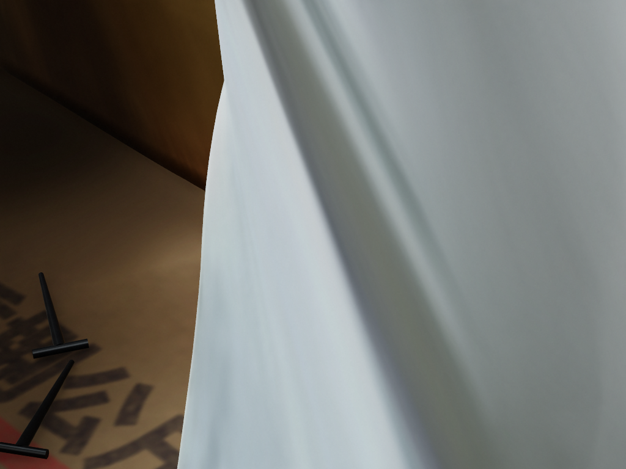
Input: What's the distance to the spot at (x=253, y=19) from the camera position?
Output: 595mm
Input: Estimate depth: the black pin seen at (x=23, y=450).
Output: 1049mm
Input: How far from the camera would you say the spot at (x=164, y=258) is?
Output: 1180mm
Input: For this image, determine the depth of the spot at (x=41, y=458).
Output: 1048mm
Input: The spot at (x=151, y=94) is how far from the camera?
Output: 1221mm
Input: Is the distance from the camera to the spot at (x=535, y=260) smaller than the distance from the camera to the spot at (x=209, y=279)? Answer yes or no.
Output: Yes
